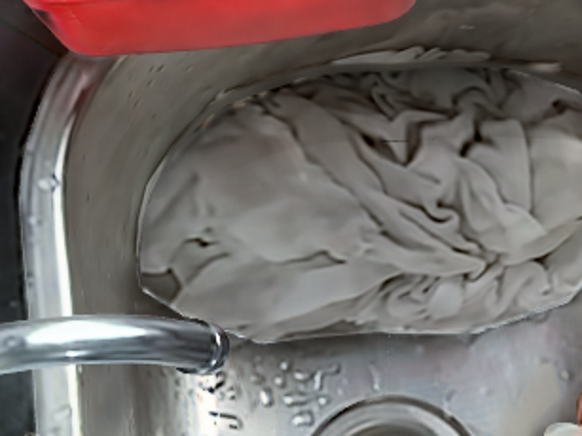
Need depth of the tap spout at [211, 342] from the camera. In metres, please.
0.663 meters.
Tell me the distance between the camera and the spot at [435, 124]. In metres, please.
0.962 meters.
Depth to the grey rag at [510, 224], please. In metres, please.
0.964 meters.
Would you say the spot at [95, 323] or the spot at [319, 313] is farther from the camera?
The spot at [319, 313].
